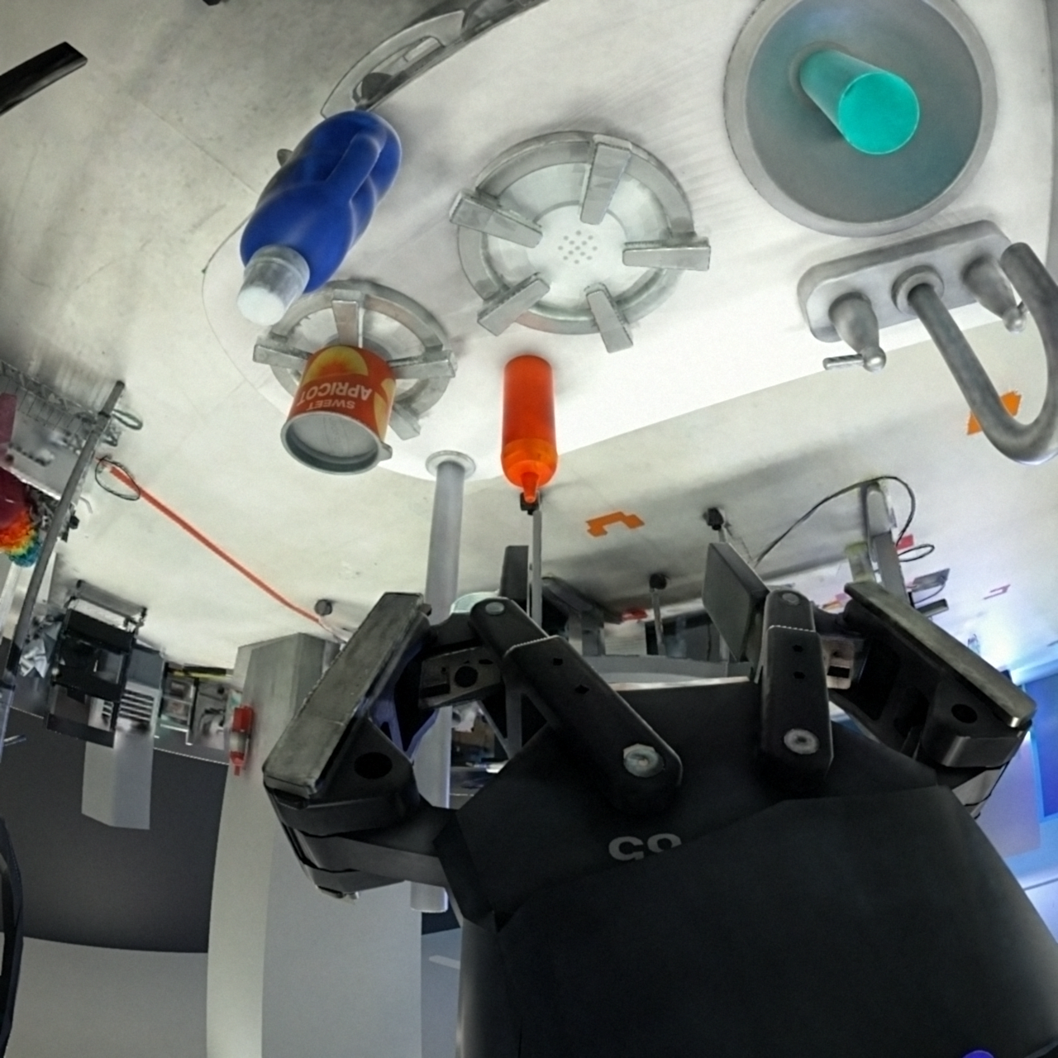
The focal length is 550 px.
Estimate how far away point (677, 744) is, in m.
0.083
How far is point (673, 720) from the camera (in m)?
0.089
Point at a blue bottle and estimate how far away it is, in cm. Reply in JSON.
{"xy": [346, 196], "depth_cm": 16.9}
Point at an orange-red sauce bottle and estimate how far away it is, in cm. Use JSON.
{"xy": [521, 393], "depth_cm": 33.6}
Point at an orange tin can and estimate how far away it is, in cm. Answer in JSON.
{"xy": [345, 378], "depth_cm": 30.2}
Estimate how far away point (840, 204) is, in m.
0.245
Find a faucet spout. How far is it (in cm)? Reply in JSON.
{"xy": [986, 404], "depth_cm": 20.6}
